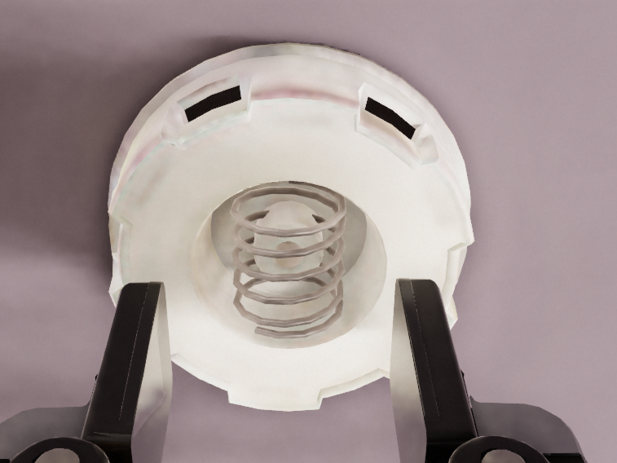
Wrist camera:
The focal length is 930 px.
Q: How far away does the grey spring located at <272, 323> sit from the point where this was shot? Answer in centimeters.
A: Roughly 15.2 cm from the viewpoint.
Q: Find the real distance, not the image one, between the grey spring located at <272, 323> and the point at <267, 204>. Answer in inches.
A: Approximately 0.9 in.
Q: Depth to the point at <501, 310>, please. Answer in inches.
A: I'd estimate 7.1 in.
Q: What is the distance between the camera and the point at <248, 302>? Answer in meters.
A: Depth: 0.167 m.
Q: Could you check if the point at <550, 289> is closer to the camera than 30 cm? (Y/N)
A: Y.
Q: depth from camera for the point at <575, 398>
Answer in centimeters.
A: Roughly 19.1 cm.
